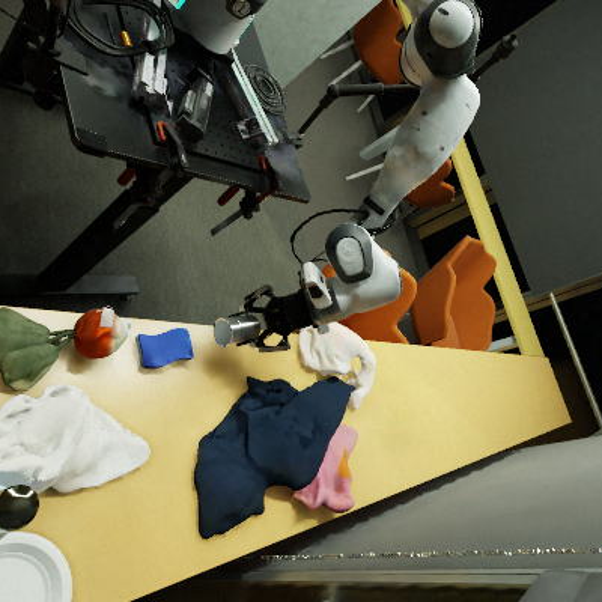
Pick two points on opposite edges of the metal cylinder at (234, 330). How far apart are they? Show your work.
True size ≈ 9.4 cm
Edge pixels: (213, 333), (260, 328)
Apparent size = √((260 − 213)² + (333 − 328)²) = 47 px
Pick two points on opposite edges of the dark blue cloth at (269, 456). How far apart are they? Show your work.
True size ≈ 23.7 cm
Edge pixels: (221, 419), (308, 485)
Apparent size = √((308 − 221)² + (485 − 419)²) = 109 px
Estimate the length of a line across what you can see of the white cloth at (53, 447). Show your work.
True size ≈ 14.9 cm
Edge pixels: (51, 385), (56, 490)
Apparent size = √((56 − 51)² + (490 − 385)²) = 105 px
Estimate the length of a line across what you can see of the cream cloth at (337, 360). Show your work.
True size ≈ 14.7 cm
Edge pixels: (323, 376), (359, 336)
Apparent size = √((359 − 323)² + (376 − 336)²) = 54 px
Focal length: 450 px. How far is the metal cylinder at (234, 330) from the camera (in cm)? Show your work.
Distance from the camera = focal length × true size ÷ apparent size = 450 × 9.4 ÷ 47 = 90.0 cm
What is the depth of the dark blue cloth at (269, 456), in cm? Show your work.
Distance from the camera = focal length × true size ÷ apparent size = 450 × 23.7 ÷ 109 = 97.8 cm
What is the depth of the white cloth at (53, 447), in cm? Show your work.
Distance from the camera = focal length × true size ÷ apparent size = 450 × 14.9 ÷ 105 = 63.9 cm
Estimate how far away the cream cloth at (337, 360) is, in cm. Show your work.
Distance from the camera = focal length × true size ÷ apparent size = 450 × 14.7 ÷ 54 = 122.5 cm
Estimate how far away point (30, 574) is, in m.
0.597
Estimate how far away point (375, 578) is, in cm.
70.8
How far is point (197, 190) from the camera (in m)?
2.207
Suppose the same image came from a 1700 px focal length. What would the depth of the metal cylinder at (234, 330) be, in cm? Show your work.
Distance from the camera = focal length × true size ÷ apparent size = 1700 × 9.4 ÷ 47 = 340.0 cm
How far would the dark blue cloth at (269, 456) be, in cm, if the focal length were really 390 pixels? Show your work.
Distance from the camera = focal length × true size ÷ apparent size = 390 × 23.7 ÷ 109 = 84.8 cm
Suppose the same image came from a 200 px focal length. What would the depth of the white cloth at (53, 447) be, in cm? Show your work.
Distance from the camera = focal length × true size ÷ apparent size = 200 × 14.9 ÷ 105 = 28.4 cm
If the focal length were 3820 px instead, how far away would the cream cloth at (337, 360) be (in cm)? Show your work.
Distance from the camera = focal length × true size ÷ apparent size = 3820 × 14.7 ÷ 54 = 1039.9 cm
